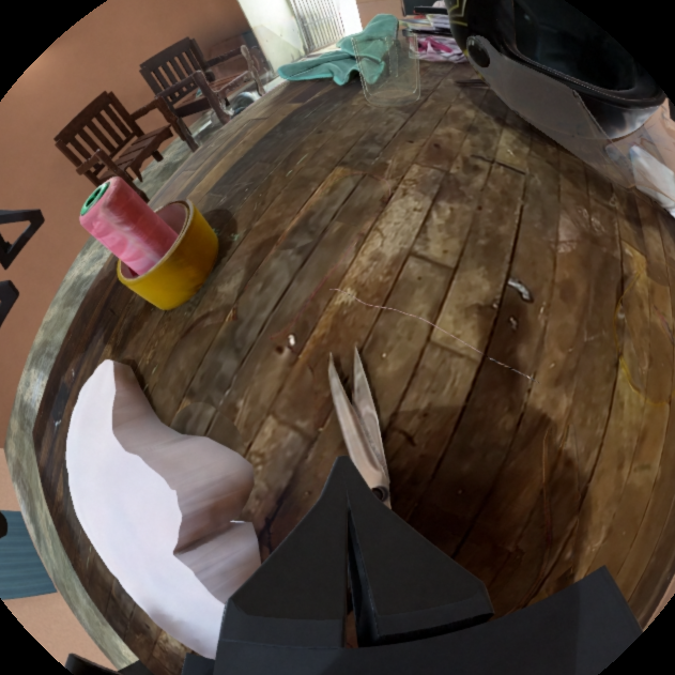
Input: Compare the depth of the clear cup @ 382,75 and the black handled scissors @ 359,441. Which is farther?
Output: clear cup
Input: what is distance between the yellow tape roll @ 190,266 and the point at 252,354
Use centimeters. Digits only.
Output: 9.4
Input: For this image, determine the depth of the pink thread spool @ 123,234. Use centimeters. Digits only.
Output: 16.5
Input: I want to know how far the black helmet @ 558,116 is from the camera. Use centimeters. Digits only.
Output: 14.8
Input: Work out how far the white fabric @ 184,527 is from the camera's viewpoint. Use centimeters. Digits only.
Output: 11.7
Input: How much distance lies between the pink thread spool @ 123,234 and the clear cup @ 382,75, point to point in centimeters? Digits only.
Output: 32.8
Input: Tell me the distance between the black handled scissors @ 359,441 and the white fabric @ 184,527. Use centimeters. Digits only.
Output: 11.2
Input: Work out how far the point at 212,441 is from the camera's viewpoint. Use centimeters. Digits only.
Output: 17.4
